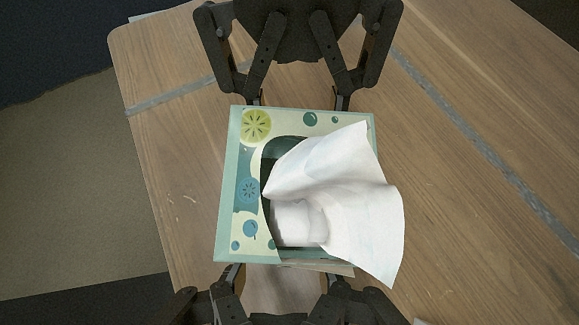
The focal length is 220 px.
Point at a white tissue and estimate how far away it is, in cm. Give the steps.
Position in the image: (362, 208)
Edge pixels: (306, 138), (365, 270)
Size in the image = sqrt((365 - 306)^2 + (270 - 138)^2) = 145 px
Real size ≈ 8.9 cm
Distance from the camera = focal length * real size / size in the image = 220 * 8.9 / 145 = 13.5 cm
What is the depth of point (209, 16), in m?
0.146
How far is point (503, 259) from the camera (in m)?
0.276
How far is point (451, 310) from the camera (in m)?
0.260
